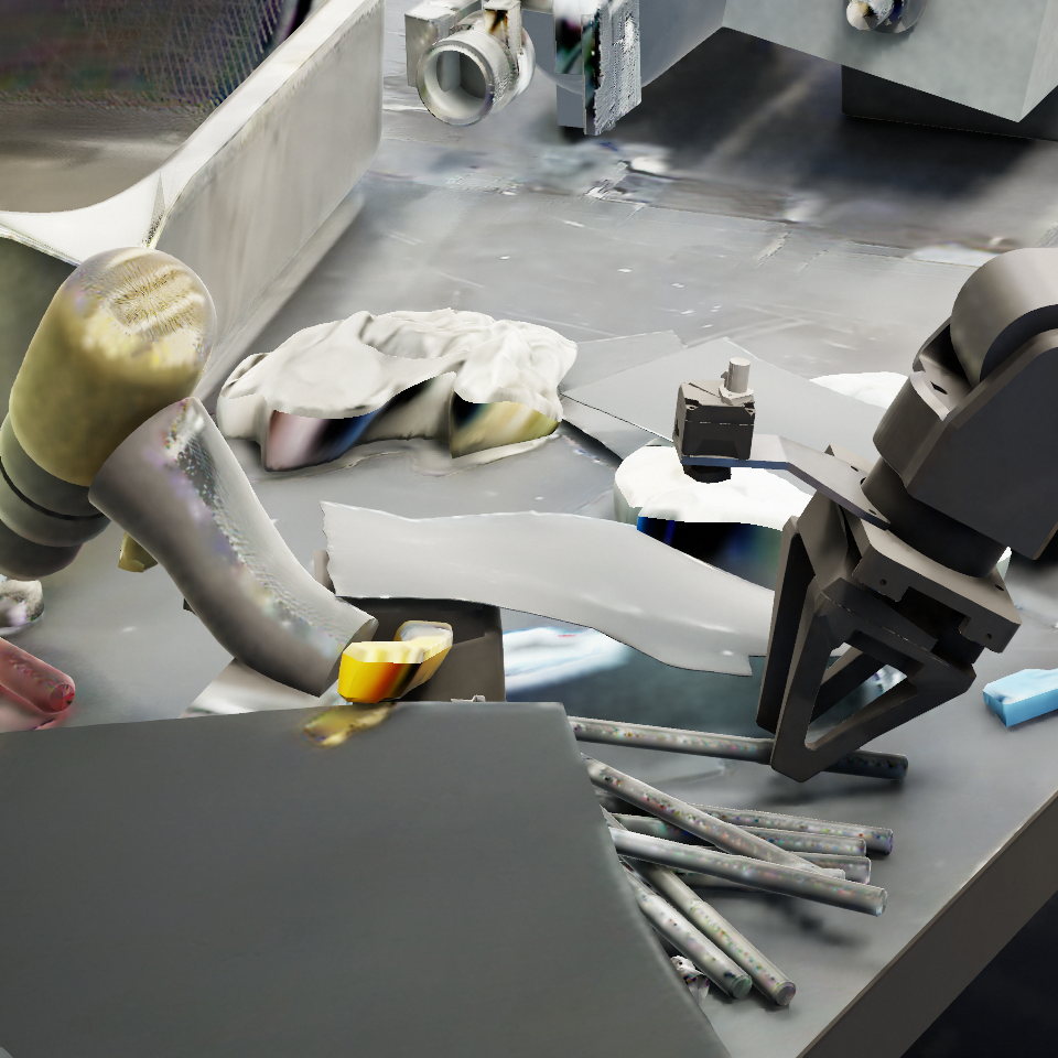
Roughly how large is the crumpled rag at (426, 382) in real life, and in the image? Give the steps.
True span: about 15.5 cm
Edges: (217, 399), (567, 372)
Apparent span = sqrt((567 - 217)^2 + (399 - 372)^2) = 351 px
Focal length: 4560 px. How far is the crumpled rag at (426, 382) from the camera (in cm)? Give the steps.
Depth = focal length * true span / apparent span = 4560 * 15.5 / 351 = 201.4 cm
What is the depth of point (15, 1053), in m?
1.476
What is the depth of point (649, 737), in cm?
166.7
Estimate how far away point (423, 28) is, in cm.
229.2
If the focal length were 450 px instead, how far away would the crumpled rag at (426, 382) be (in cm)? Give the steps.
Depth = focal length * true span / apparent span = 450 * 15.5 / 351 = 19.9 cm
